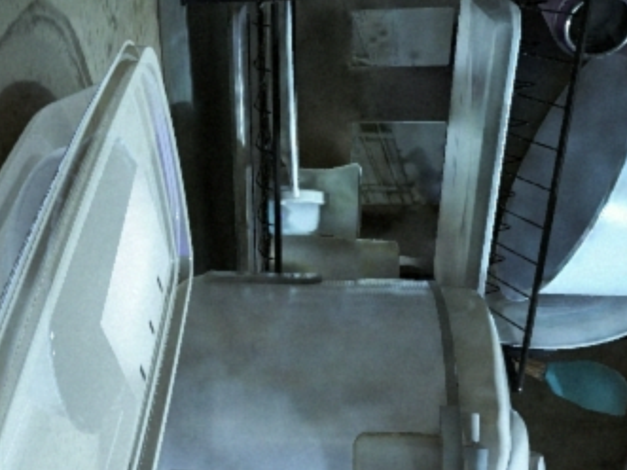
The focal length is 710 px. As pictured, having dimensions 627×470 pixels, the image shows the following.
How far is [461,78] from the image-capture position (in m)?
0.786

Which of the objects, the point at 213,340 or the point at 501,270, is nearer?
the point at 213,340

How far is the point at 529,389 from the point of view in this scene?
3.584ft

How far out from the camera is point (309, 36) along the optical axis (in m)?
0.878

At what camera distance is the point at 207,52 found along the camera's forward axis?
2.421 ft

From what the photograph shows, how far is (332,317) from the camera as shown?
45.6cm

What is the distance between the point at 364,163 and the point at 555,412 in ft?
1.616

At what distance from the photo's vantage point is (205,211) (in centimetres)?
74.0

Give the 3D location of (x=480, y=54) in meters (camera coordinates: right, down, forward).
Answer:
(0.149, -0.165, 0.685)

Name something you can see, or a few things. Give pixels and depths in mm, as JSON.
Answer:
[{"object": "teal spatula", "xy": [605, 381], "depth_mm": 939}, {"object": "black dish rack", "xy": [465, 171], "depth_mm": 742}]

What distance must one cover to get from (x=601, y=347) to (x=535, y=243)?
273 mm

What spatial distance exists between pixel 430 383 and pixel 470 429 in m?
0.034

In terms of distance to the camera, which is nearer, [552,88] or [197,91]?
[197,91]

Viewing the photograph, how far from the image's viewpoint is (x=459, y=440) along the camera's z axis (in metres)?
0.399

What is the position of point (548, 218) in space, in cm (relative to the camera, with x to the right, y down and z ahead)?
(21.1, -1.4, 68.3)

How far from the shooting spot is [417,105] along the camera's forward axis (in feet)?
2.989

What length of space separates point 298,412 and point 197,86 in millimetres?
388
